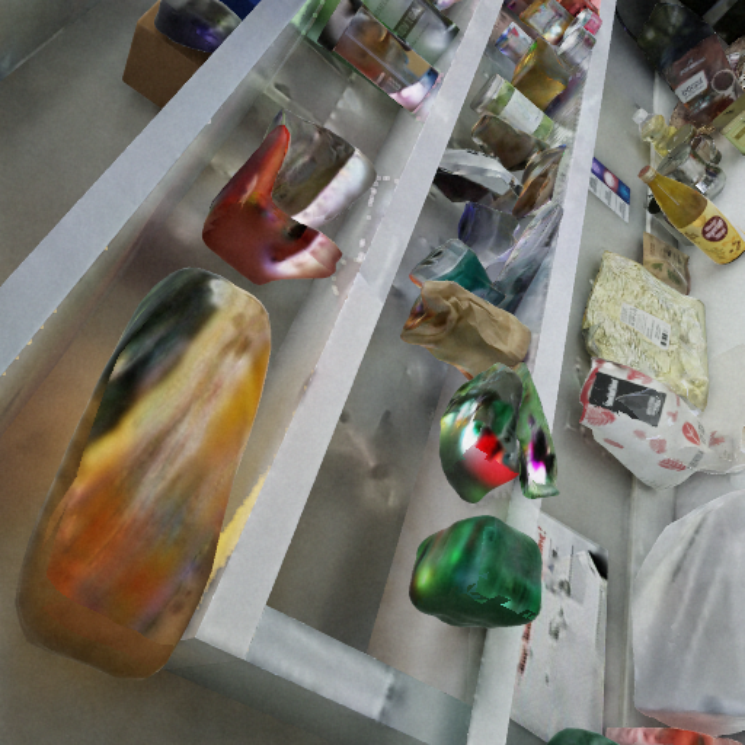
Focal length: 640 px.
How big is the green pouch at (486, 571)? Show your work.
True size ≈ 11.2 cm
Edge pixels: (413, 569), (541, 573)
Apparent size = sqrt((541 - 413)^2 + (573 - 569)^2) = 128 px
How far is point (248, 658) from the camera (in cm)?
45.0
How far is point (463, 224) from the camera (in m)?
0.967
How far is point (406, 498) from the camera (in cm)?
82.5
